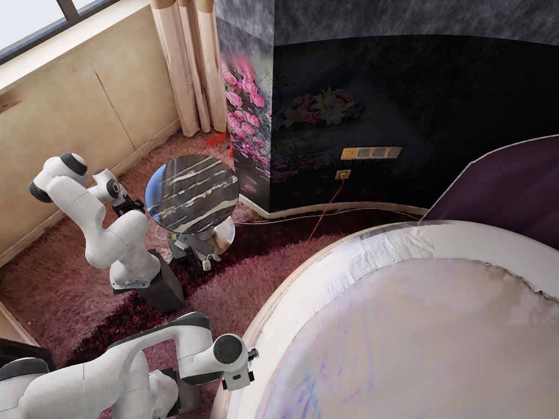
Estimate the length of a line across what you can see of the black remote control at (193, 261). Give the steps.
Real span ≈ 18.7 cm
Opposite edges: (187, 247), (199, 274)
Span in the image = √((199 - 187)² + (274 - 247)²) = 30 px
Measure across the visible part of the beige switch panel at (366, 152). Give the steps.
Real span ≈ 32.3 cm
Opposite edges: (341, 153), (400, 152)
Span in the image = √((400 - 341)² + (153 - 152)²) = 59 px
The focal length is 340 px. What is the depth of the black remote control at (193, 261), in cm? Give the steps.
Depth = focal length · real span / span in the image = 340 · 18.7 / 30 = 211.9 cm
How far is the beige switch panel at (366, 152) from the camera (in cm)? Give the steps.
Depth = focal length · real span / span in the image = 340 · 32.3 / 59 = 186.1 cm
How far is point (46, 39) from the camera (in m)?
1.712
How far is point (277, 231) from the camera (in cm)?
229.6
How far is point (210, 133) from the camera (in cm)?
267.8
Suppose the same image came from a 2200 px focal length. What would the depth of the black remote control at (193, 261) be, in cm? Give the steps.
Depth = focal length · real span / span in the image = 2200 · 18.7 / 30 = 1371.3 cm
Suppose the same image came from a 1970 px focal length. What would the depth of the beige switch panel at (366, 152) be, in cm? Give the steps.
Depth = focal length · real span / span in the image = 1970 · 32.3 / 59 = 1078.5 cm
